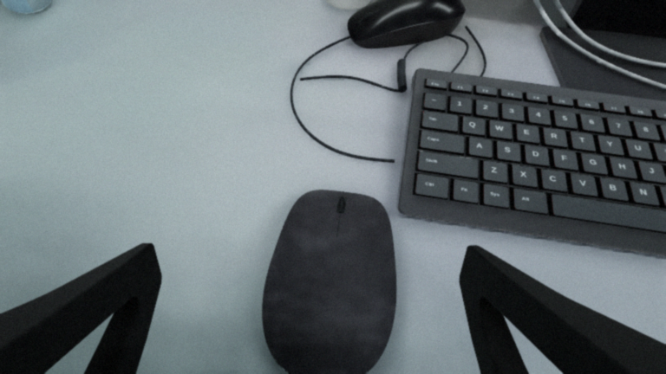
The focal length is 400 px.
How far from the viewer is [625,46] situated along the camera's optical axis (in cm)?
37.4

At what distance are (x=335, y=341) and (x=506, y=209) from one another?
0.137 metres

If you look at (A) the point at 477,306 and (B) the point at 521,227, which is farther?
(B) the point at 521,227

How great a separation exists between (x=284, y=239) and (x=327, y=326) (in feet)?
0.174

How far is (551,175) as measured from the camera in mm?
256

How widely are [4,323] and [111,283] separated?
0.074 feet

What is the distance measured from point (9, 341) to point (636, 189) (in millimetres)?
309

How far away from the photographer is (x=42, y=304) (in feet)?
0.244

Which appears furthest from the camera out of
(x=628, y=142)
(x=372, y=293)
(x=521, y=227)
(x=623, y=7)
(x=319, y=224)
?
(x=623, y=7)

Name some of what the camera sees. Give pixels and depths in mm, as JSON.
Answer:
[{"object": "black computer mouse", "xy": [383, 27], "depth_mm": 352}, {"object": "grey computer mouse", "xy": [351, 259], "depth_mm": 194}, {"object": "dark grey keyboard", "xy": [552, 139], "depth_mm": 273}]

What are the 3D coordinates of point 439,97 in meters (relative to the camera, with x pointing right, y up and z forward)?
(0.077, 0.065, 0.292)

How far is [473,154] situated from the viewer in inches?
10.36

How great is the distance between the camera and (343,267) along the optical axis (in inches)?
7.48

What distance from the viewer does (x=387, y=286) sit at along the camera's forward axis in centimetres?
19.2

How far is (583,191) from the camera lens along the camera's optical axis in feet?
0.819

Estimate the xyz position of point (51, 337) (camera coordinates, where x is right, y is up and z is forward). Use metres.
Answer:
(-0.050, -0.027, 0.071)

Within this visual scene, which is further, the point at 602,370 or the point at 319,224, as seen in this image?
the point at 319,224

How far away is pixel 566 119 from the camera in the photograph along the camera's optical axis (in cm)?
28.4
